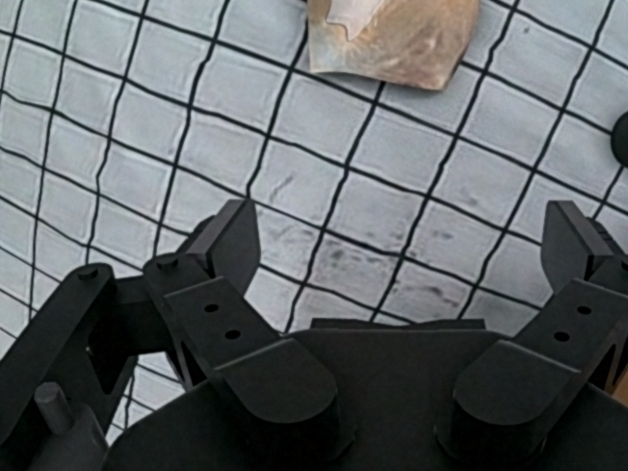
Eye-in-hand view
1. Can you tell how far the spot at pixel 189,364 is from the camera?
9.2 cm
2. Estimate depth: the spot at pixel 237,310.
8.3 cm
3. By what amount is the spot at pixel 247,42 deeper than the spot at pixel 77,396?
17.5 cm
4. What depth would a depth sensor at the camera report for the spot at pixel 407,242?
28.7 cm
